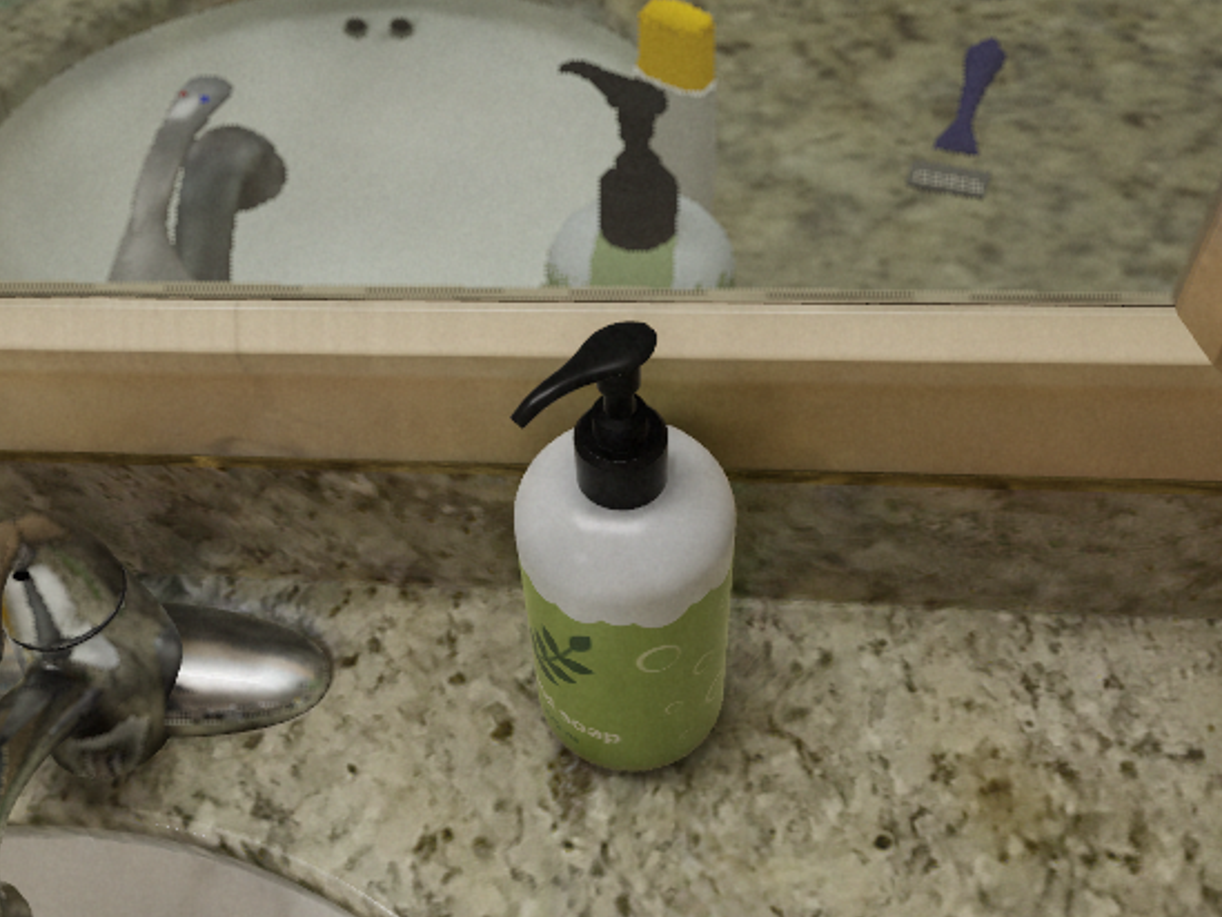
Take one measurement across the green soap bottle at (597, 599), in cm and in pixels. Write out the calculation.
Physical size ≈ 6.3 cm
Edges: (525, 603), (729, 594)
Size in the image = √((729 − 525)² + (603 − 594)²) = 204 px
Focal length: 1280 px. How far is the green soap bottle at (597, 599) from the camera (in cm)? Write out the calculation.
Distance from the camera = focal length × physical size ÷ size in the image = 1280 × 6.3 ÷ 204 = 39.5 cm
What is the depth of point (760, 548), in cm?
46.3
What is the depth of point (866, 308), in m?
0.380
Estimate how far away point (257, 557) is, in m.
0.507
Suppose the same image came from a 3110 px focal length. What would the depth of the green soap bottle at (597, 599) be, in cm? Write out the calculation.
Distance from the camera = focal length × physical size ÷ size in the image = 3110 × 6.3 ÷ 204 = 96.0 cm
